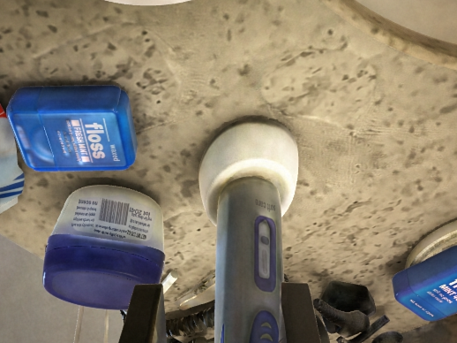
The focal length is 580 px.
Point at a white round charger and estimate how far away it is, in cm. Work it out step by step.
Position in the image: (265, 138)
Edges: (198, 177), (298, 162)
Apparent size = √((298 - 198)² + (177 - 162)²) = 101 px
Actual size ≈ 4.9 cm
Distance = focal length · actual size / apparent size = 580 · 4.9 / 101 = 28.1 cm
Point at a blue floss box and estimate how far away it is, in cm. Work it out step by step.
Position in the image: (54, 140)
Edges: (11, 129), (134, 127)
Apparent size = √((134 - 11)² + (129 - 127)²) = 123 px
Actual size ≈ 5.3 cm
Distance = focal length · actual size / apparent size = 580 · 5.3 / 123 = 25.0 cm
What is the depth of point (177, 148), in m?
0.283
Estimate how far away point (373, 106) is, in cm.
26.5
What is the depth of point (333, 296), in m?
0.356
